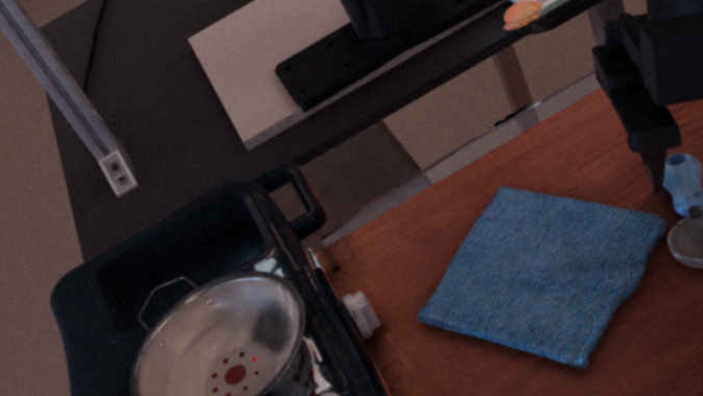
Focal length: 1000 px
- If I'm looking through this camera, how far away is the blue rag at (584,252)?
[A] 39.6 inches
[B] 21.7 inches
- [B] 21.7 inches
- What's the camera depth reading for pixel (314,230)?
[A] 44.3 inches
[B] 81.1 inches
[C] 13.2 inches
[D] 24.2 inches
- [D] 24.2 inches
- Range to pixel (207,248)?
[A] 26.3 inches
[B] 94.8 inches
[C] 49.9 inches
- [A] 26.3 inches
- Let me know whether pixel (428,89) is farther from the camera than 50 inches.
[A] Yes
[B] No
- [B] No
